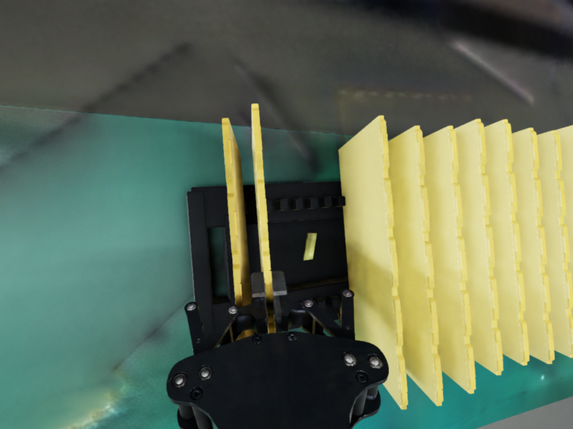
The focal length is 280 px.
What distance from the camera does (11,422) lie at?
0.708 ft

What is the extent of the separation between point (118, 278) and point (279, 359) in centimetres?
20.5

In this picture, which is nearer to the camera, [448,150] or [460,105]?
[448,150]

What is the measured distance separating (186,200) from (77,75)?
0.492ft

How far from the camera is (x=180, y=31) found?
27.8 centimetres

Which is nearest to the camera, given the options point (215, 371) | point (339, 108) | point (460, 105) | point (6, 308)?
point (215, 371)

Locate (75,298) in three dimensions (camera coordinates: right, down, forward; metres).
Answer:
(-0.192, 0.076, 0.236)

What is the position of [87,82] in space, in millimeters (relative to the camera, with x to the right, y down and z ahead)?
(-187, -123, 245)

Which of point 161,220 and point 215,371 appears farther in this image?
point 161,220

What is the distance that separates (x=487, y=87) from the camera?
446mm

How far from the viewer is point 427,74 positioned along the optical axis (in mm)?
403

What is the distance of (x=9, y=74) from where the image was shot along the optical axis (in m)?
0.222

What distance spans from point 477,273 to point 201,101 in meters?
0.310

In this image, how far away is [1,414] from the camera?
21.3cm

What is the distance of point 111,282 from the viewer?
9.74 inches

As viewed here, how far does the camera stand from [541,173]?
0.300 m

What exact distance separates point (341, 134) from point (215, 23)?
0.614 feet

